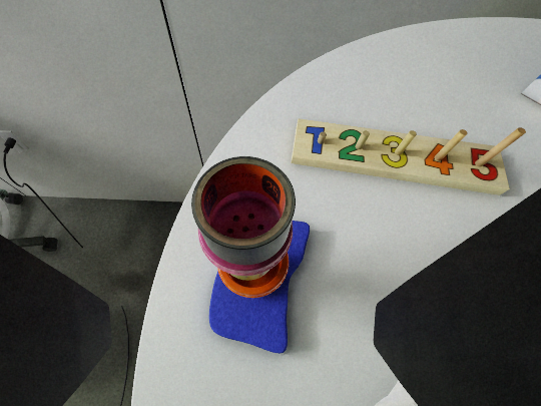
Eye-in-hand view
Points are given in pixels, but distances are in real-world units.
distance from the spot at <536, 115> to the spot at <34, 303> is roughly 19.7 inches
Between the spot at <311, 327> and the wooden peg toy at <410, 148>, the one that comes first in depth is the spot at <311, 327>.
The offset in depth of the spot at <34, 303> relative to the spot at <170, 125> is -36.3 inches.
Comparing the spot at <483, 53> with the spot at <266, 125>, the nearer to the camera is the spot at <266, 125>.
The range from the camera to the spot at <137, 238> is 53.5 inches.
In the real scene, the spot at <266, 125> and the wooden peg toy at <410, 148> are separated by 6.2 inches, point to point.
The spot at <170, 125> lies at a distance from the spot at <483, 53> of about 33.1 inches.
